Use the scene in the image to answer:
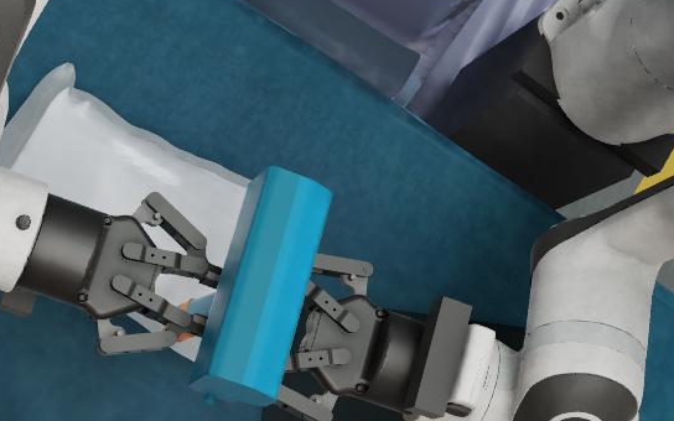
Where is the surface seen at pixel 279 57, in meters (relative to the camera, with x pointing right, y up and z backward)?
(-0.054, 0.143, -1.767)

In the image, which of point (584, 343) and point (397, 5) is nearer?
point (584, 343)

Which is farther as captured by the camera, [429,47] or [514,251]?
[429,47]

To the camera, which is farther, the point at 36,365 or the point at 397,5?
the point at 397,5

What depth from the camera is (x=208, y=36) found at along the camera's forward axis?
1749 millimetres

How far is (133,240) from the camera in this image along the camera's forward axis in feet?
4.739

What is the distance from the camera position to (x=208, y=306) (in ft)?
4.836

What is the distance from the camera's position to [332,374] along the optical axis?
150.0 centimetres

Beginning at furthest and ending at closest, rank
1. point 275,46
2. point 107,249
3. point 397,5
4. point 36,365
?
point 397,5 > point 275,46 > point 36,365 > point 107,249

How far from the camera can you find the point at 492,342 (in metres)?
1.467

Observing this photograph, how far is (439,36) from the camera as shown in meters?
1.967

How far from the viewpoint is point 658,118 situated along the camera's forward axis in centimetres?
178.6

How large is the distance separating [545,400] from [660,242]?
0.489 feet

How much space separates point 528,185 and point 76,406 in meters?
0.595

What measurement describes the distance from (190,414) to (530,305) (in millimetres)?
350

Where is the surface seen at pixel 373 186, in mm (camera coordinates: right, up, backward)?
(34, 23, -1773)

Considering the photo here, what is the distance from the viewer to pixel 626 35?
1712mm

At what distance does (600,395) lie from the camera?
4.708 feet

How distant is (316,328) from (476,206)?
0.347m

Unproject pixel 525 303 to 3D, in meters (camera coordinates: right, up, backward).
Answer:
(0.179, -0.089, -1.798)

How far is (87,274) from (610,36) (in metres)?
0.588

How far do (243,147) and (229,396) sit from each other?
400 mm

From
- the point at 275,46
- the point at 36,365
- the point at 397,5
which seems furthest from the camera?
the point at 397,5
